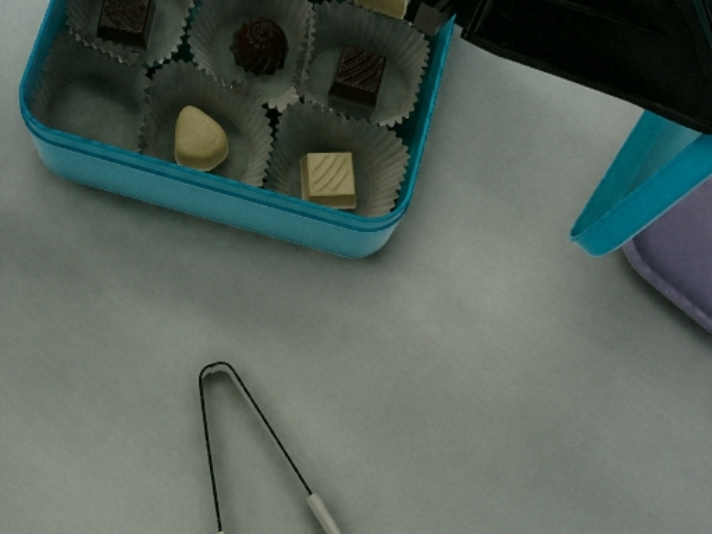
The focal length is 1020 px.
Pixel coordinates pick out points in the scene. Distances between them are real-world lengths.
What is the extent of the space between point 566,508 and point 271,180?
21.5cm

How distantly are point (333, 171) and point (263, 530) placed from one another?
17.4cm

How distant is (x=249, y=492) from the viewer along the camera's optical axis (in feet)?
1.58

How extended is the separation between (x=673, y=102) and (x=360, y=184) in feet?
0.75

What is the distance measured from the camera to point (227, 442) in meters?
0.48

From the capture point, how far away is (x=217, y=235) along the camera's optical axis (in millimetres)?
508

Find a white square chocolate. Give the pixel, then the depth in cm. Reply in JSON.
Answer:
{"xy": [331, 177], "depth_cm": 50.2}

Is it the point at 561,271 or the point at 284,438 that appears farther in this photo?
the point at 561,271

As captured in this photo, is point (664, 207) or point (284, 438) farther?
point (284, 438)

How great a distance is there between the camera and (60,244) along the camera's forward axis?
0.50 m

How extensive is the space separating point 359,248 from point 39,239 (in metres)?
0.15

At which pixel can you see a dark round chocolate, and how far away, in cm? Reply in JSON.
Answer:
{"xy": [253, 47], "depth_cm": 51.1}

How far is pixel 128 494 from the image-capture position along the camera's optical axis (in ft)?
1.55

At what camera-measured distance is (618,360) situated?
0.52 meters

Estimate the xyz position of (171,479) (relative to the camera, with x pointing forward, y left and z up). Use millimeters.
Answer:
(477, 86, -99)

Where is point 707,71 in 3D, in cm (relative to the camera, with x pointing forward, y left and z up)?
(30.1, -10.3, 5.7)

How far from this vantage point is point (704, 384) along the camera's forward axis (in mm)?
526

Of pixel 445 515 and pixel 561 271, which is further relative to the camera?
pixel 561 271

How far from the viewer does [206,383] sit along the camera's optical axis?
49.0 cm
